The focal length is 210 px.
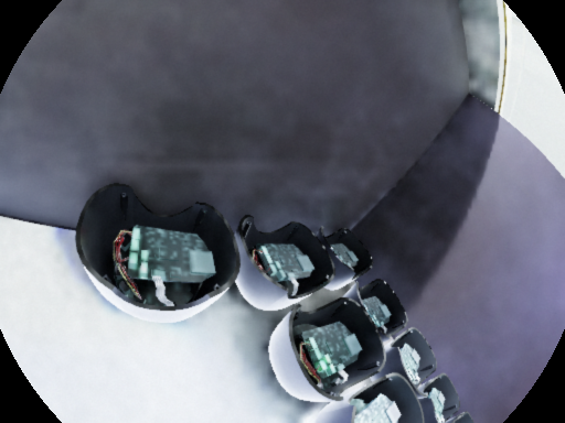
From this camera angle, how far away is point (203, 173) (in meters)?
0.123

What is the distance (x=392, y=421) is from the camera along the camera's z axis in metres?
0.083

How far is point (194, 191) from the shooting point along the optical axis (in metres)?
0.130

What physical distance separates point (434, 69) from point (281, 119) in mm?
170

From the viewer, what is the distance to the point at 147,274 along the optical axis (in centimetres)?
8.5

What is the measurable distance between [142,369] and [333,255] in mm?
184

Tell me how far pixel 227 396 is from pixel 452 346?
0.277m

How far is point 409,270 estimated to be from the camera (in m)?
0.239

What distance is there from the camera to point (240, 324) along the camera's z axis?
0.438ft

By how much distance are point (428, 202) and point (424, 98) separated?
5.39 inches

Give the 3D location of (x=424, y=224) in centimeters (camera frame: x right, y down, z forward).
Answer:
(18.8, 1.7, 23.6)

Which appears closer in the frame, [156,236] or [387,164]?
[156,236]

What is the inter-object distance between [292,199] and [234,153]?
0.254 ft

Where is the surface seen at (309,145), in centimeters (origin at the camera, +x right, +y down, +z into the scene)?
(2.0, -4.8, 14.7)

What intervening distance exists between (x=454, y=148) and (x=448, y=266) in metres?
0.158

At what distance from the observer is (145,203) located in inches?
4.55

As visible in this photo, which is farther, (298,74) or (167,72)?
(298,74)

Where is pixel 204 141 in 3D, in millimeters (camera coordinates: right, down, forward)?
(-44, -39, 108)

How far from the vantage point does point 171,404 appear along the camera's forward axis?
64mm

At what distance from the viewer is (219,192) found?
14.0cm
